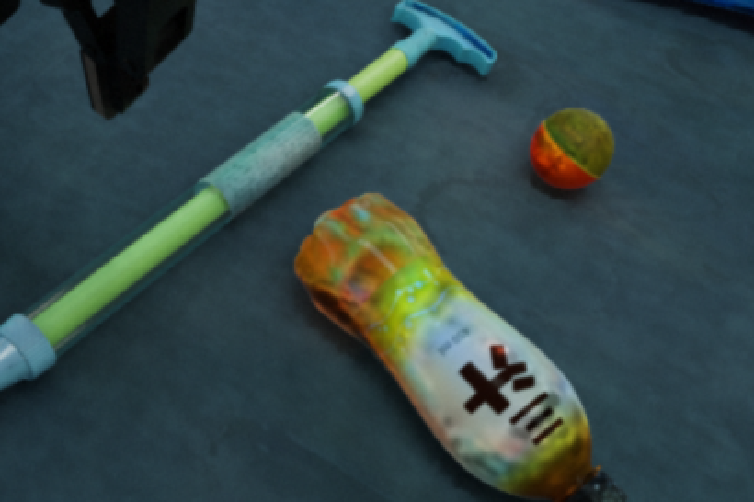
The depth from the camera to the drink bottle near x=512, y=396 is 17.3 inches.
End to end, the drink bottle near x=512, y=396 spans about 7.1 inches.
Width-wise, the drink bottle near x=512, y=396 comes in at 2.3 inches.
